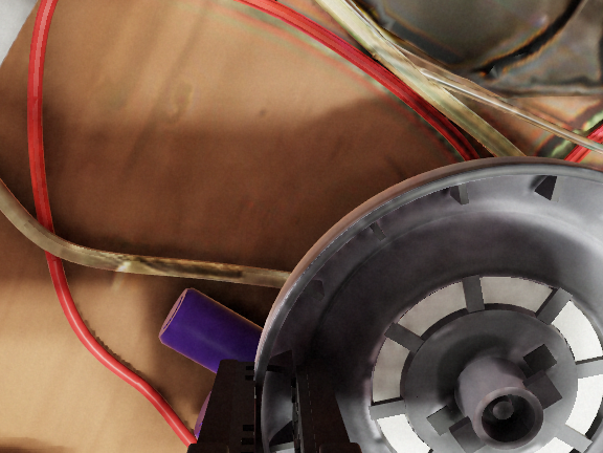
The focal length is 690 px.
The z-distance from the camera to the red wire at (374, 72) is 171 millimeters.
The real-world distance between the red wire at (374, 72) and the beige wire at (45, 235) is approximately 93 millimeters.
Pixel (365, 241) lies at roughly 144 millimeters from the camera.
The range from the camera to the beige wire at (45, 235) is 174 millimeters.
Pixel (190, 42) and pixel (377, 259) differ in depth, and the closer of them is pixel (377, 259).
